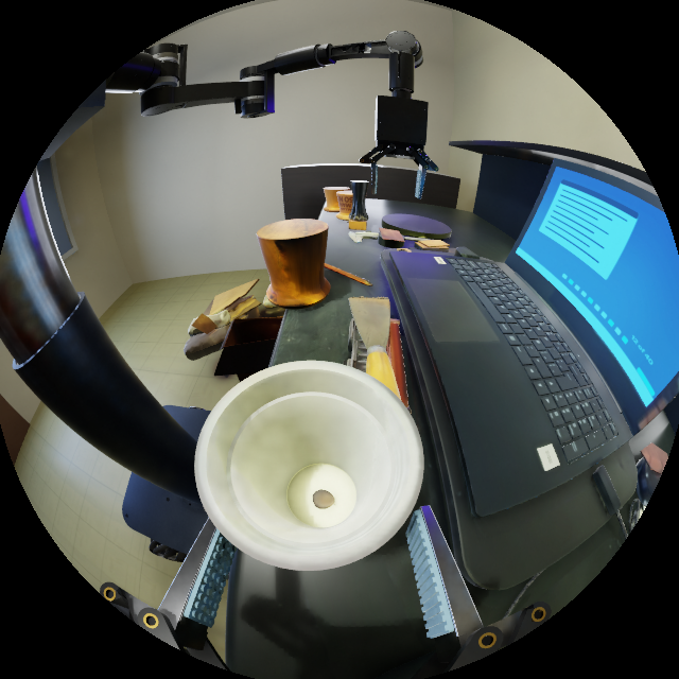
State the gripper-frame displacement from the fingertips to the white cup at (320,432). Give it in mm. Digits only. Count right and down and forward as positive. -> (-2, -28, 29)
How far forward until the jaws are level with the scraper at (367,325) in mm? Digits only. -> 161
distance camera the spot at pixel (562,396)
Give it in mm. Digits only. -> 154
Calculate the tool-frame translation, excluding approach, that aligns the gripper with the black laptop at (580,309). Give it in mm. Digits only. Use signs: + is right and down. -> (330, -92)
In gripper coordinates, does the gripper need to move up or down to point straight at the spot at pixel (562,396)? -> up
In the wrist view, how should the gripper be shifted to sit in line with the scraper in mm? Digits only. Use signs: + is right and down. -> (36, -58)
